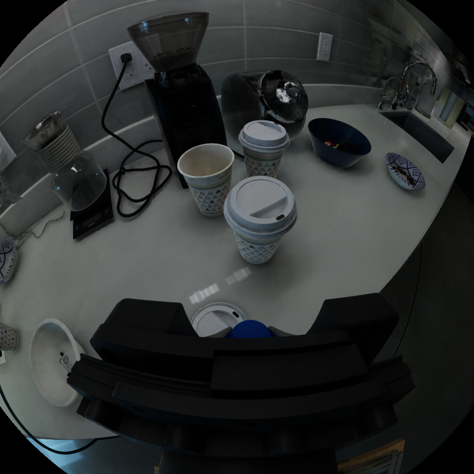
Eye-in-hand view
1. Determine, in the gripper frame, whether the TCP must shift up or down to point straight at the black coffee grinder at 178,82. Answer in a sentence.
Move up.
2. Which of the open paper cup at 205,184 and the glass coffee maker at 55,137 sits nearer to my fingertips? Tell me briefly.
Looks like the open paper cup.
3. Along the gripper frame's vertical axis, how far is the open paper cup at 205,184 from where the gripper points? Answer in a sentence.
Move 81 mm up.
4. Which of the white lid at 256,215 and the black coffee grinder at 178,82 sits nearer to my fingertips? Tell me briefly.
Looks like the white lid.
